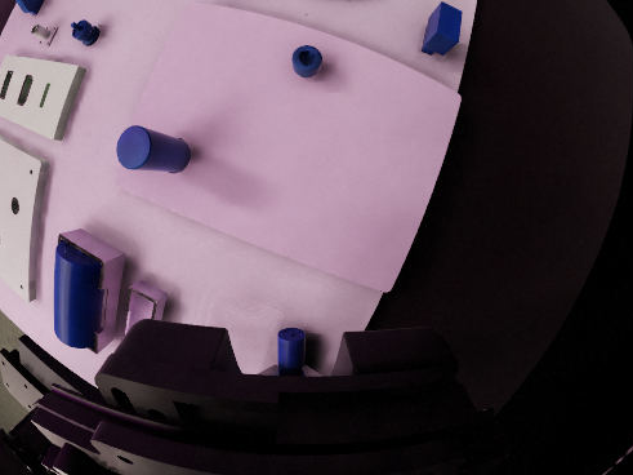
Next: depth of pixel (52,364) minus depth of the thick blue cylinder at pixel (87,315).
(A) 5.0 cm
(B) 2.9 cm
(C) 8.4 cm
A

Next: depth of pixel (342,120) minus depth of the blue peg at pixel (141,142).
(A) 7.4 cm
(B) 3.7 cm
B

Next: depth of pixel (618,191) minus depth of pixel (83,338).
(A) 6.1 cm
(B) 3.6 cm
B

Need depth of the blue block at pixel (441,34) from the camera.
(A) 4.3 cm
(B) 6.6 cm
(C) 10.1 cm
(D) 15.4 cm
C

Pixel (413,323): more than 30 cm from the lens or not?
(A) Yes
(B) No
B

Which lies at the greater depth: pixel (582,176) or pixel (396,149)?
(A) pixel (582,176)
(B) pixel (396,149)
A

